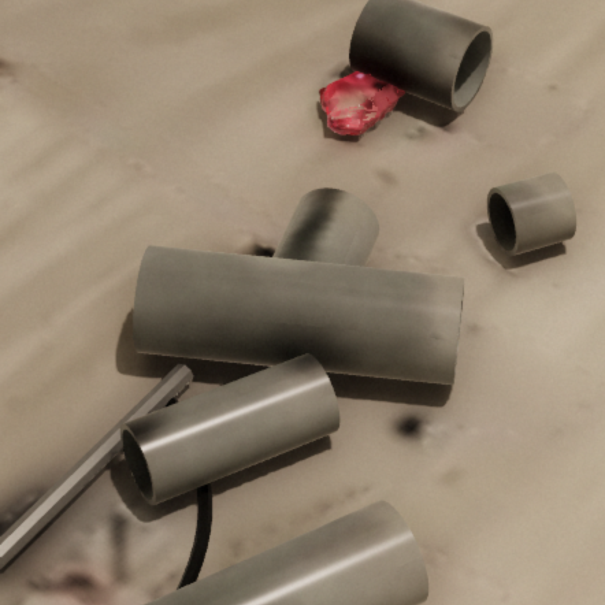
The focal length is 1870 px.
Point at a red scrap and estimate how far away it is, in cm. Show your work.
Location: (346, 101)
Edge pixels: (349, 75), (373, 124)
Size in pixels = √((373 - 349)² + (124 - 75)²) = 55 px
Actual size ≈ 2.1 cm
Depth = focal length · actual size / size in pixels = 1870 · 2.1 / 55 = 71.4 cm
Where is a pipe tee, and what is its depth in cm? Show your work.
Location: (175, 311)
Edge pixels: (141, 260), (463, 293)
Size in pixels = √((463 - 141)² + (293 - 260)²) = 324 px
Actual size ≈ 10.2 cm
Depth = focal length · actual size / size in pixels = 1870 · 10.2 / 324 = 58.9 cm
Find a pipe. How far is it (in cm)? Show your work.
Location: (281, 397)
Edge pixels: (128, 468), (332, 386)
Size in pixels = √((332 - 128)² + (468 - 386)²) = 220 px
Actual size ≈ 6.6 cm
Depth = focal length · actual size / size in pixels = 1870 · 6.6 / 220 = 56.1 cm
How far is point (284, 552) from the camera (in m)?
0.513
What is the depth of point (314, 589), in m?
0.506
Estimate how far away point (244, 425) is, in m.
0.555
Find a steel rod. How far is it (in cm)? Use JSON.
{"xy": [177, 374], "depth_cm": 59.0}
